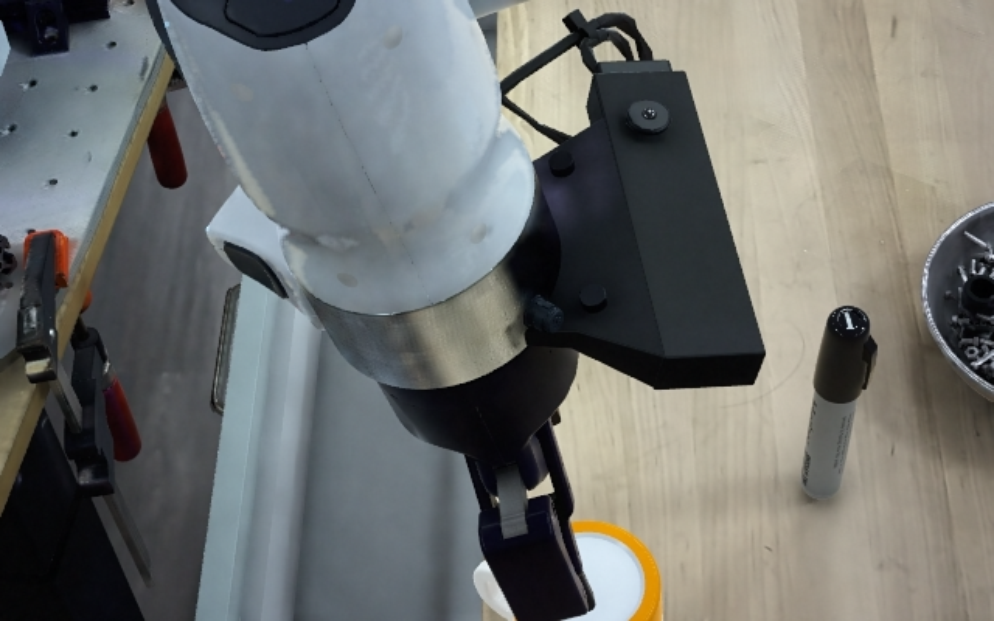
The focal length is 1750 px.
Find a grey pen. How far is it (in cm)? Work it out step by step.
Location: (830, 430)
Opposite edges: (806, 443), (847, 450)
Apparent size = sqrt((847 - 806)^2 + (450 - 443)^2) = 42 px
Real size: about 2.0 cm
Depth = focal length * real size / apparent size = 1750 * 2.0 / 42 = 83.3 cm
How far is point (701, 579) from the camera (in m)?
0.87
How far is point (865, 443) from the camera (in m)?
0.91
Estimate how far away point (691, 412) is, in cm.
93.0
